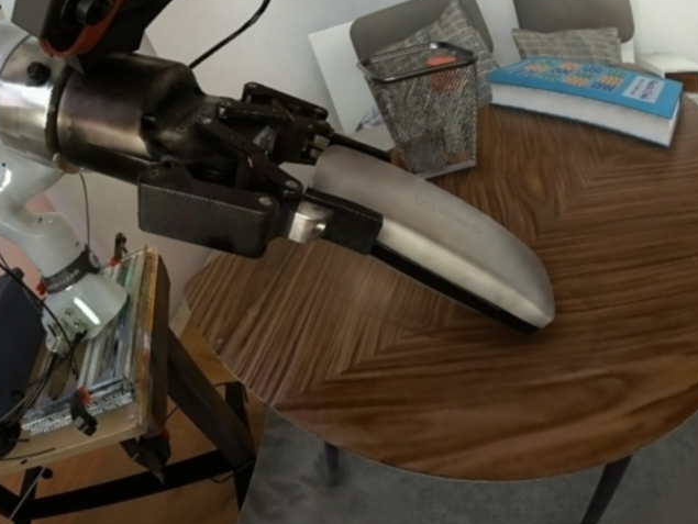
From the viewpoint of this photo, the glasses case seen at (463, 260) is 19.7 centimetres away.
In this image, the depth of the wire mesh container seen at (471, 62) is roughly 30.3 centimetres.
In this image, the depth of the spot at (46, 219) is roughly 59.9 centimetres.
Checking the spot at (296, 271) against the spot at (118, 115), the farther from the camera turns out to be the spot at (296, 271).
